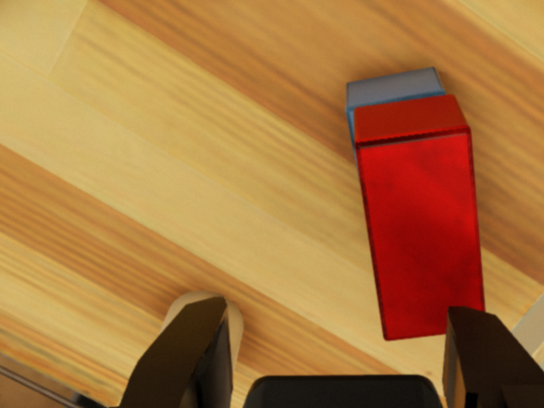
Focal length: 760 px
find the forward offset of the red arch near column 426, row 156 from the fingertips along the gripper's axis
Report lengths in cm. 2.0 centimetres.
find the forward offset of the blue block near column 415, row 88 from the fingertips along the gripper's axis
Report lengths in cm. 5.7 centimetres.
find the forward offset of point column 92, row 310 from the fingertips along the gripper's axis
Report lengths in cm. 8.1 centimetres.
